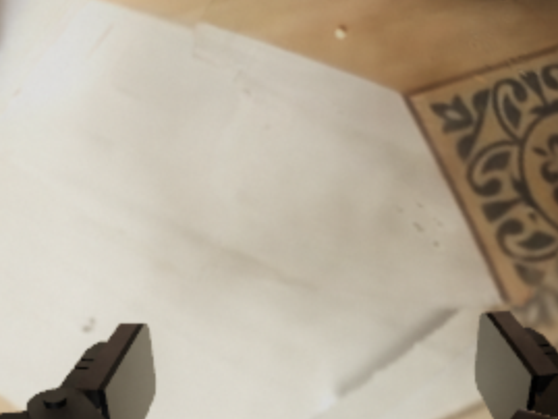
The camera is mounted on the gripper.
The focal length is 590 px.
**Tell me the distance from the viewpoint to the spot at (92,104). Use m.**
The depth is 0.223 meters.

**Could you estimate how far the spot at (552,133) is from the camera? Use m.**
I'd estimate 0.214 meters.

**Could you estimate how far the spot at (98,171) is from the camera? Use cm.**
Somewhere near 21.2 centimeters.

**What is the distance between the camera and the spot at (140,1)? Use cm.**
About 24.3 centimeters from the camera.

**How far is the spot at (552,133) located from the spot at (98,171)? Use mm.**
Approximately 177 millimeters.

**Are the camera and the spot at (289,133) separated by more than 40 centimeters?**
no

